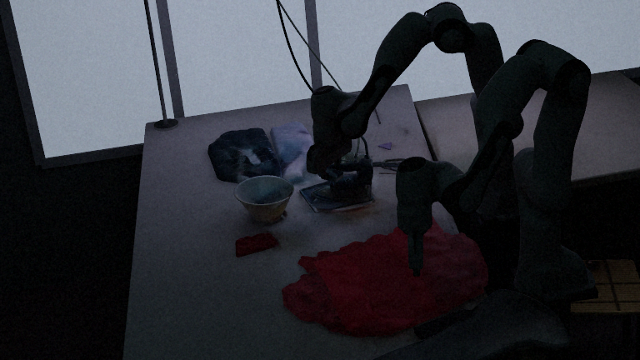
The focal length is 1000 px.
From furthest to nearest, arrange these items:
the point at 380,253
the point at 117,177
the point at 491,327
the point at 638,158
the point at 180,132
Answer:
the point at 117,177, the point at 180,132, the point at 638,158, the point at 380,253, the point at 491,327

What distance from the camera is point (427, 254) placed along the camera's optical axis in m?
3.034

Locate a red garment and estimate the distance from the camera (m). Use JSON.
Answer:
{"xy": [448, 279], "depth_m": 2.899}

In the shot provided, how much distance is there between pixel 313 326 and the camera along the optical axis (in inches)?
108.95

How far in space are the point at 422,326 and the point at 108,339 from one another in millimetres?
1796

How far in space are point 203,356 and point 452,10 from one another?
4.006 feet

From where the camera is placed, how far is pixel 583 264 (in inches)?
109.89

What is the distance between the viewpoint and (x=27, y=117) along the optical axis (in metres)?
4.088

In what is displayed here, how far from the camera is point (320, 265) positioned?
3.030 m

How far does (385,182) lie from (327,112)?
521mm

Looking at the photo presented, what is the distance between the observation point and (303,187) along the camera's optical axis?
3515 mm

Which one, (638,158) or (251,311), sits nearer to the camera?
(251,311)

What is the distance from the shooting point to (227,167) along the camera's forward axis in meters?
3.629

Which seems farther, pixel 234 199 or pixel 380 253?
pixel 234 199

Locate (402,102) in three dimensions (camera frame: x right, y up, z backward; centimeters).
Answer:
(33.9, 32.2, -412.1)

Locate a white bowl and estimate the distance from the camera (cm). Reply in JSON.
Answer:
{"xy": [265, 197], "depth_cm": 338.3}

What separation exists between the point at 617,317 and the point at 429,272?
1.323m

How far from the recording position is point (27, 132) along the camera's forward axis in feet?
13.500

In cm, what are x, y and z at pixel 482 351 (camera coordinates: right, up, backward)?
(39.5, -41.8, -243.5)
